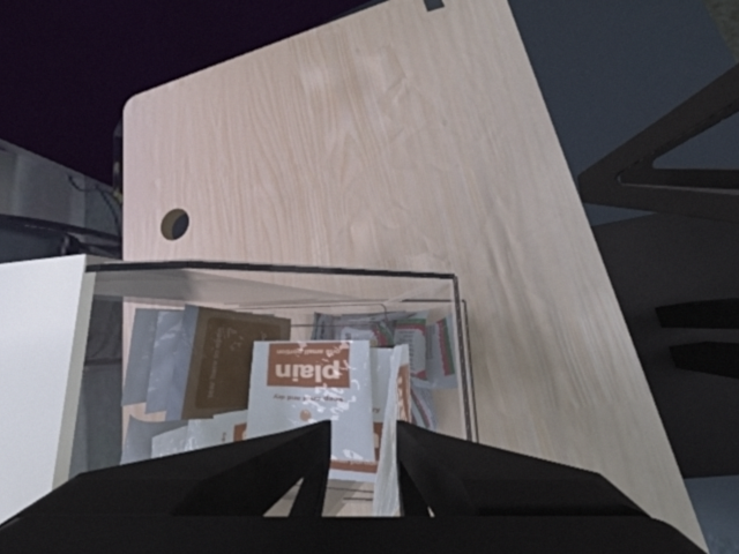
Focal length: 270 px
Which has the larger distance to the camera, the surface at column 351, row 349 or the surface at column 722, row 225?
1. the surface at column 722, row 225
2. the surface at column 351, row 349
1. the surface at column 722, row 225
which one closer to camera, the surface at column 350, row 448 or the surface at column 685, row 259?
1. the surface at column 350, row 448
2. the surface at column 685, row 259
1. the surface at column 350, row 448
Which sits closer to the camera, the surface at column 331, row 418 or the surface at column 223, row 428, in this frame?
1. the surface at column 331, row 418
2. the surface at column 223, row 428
1. the surface at column 331, row 418
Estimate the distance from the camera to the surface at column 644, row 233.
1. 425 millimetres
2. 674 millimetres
2. 674 millimetres
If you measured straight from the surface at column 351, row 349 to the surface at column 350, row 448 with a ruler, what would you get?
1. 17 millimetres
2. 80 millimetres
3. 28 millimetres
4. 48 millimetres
4. 48 millimetres
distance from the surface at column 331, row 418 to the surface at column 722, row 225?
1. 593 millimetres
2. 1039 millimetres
2. 1039 millimetres
